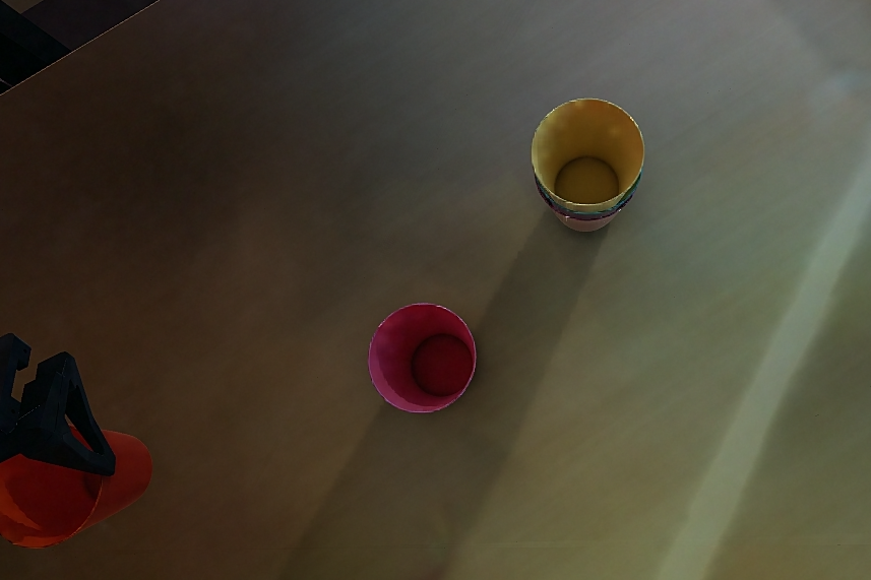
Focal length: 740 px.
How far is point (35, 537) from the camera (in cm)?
46.6
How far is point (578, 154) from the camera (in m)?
0.578
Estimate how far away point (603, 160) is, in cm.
57.9
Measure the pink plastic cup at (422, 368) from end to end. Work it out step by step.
Real size ≈ 7.7 cm
Edge pixels: (422, 302), (422, 413)
Apparent size = 413 - 302 = 111 px
